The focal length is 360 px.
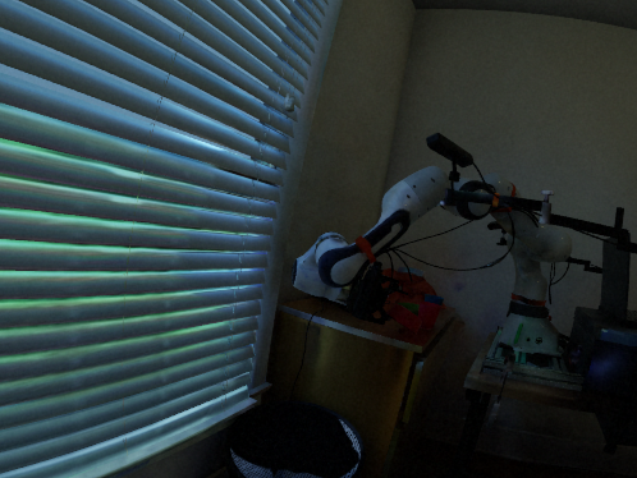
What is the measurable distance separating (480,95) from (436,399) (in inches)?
64.94

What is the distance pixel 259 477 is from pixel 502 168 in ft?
5.49

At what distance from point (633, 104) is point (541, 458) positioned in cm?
194.2

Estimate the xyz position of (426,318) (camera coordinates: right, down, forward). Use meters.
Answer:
(0.351, 0.266, 1.125)

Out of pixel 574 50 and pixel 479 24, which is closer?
pixel 574 50

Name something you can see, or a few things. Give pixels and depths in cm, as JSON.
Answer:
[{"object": "black round bin", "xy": [319, 455], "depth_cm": 86.8}]

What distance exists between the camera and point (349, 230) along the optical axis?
63.59 inches

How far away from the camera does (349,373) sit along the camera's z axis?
1.03 m

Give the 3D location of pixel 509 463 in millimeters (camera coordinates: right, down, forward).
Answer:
(946, 1183, 1419)

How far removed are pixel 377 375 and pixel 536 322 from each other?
510 mm

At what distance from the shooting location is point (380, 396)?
3.226 ft

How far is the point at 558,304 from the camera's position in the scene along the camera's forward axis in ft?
4.73

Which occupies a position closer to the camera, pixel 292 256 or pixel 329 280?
pixel 329 280

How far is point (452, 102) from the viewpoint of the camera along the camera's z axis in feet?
5.73

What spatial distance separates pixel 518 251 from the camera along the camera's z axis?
1.01 metres

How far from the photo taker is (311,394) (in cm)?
109.2

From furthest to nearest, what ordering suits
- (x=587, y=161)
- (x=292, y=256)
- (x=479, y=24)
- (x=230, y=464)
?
1. (x=479, y=24)
2. (x=587, y=161)
3. (x=292, y=256)
4. (x=230, y=464)

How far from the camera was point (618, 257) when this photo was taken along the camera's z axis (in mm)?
793
